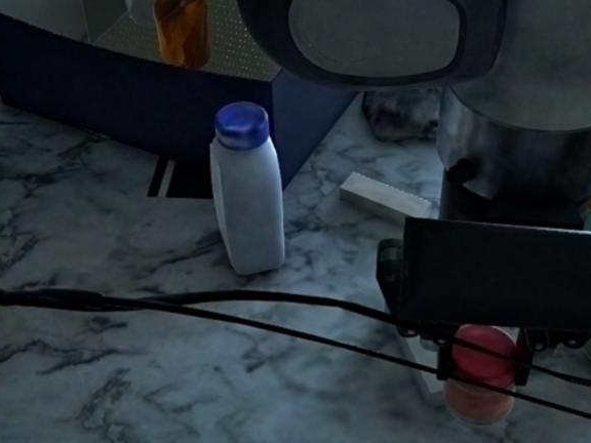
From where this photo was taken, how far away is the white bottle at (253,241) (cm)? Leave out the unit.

74.0

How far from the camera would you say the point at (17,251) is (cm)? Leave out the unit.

79.8

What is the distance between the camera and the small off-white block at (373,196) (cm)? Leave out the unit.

81.3

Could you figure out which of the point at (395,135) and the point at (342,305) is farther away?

point at (395,135)

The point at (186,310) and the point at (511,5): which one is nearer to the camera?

point at (511,5)

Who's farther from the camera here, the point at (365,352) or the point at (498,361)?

point at (498,361)

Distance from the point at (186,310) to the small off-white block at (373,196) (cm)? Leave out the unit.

33.7

